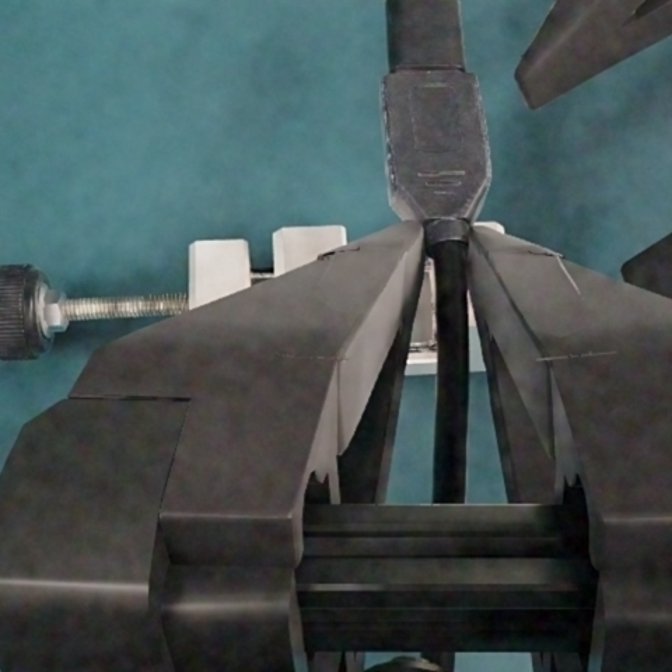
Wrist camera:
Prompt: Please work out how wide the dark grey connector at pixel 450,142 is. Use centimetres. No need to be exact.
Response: Just about 2 cm.

